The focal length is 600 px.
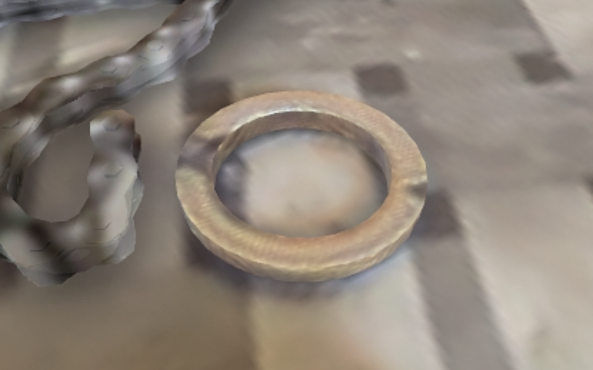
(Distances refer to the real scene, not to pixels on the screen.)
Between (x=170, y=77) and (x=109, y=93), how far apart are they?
0.015 meters

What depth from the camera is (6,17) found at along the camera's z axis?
0.532ft

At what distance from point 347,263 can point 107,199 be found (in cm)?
4.7

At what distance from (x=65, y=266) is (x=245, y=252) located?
3.2cm

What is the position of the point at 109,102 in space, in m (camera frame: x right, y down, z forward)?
(-0.044, -0.019, 0.141)

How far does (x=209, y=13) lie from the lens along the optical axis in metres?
0.155

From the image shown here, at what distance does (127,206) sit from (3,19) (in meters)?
0.080

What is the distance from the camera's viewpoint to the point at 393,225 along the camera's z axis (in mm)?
112

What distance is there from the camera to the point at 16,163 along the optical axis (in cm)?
12.7

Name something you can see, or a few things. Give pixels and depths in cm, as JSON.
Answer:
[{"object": "bronze ring", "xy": [217, 229], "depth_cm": 11.1}]

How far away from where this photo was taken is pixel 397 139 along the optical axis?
126mm

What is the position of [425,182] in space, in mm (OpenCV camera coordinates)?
(26, -1, 119)

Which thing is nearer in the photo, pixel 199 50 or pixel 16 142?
pixel 16 142

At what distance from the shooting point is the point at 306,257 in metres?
0.107

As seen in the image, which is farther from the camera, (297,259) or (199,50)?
(199,50)

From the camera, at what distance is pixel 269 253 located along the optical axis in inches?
4.24

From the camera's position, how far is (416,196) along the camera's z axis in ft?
0.382
